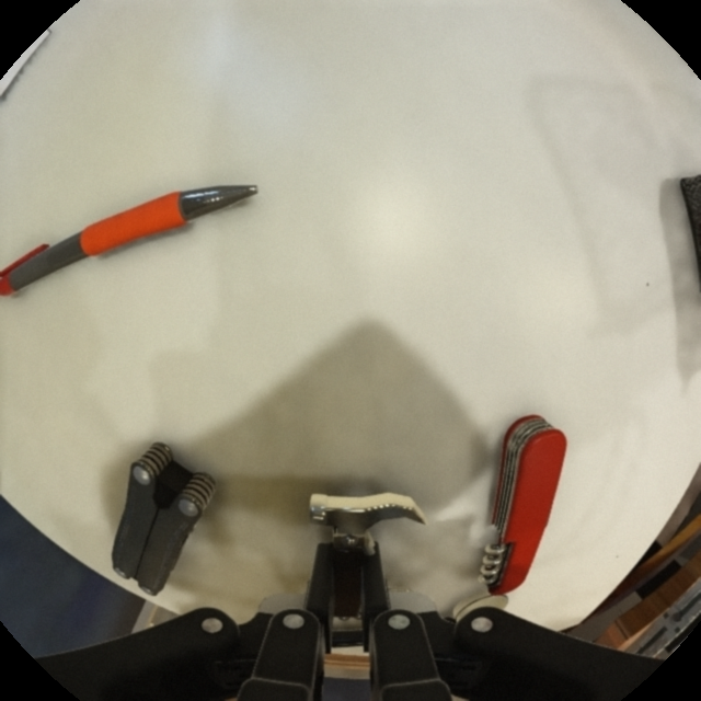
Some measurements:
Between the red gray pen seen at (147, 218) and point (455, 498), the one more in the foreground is the red gray pen seen at (147, 218).
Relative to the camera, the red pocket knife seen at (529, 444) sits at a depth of 3 inches.
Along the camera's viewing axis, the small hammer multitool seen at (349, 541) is 3 inches out.
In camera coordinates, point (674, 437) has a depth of 4 inches.
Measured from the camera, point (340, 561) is 3 inches away.
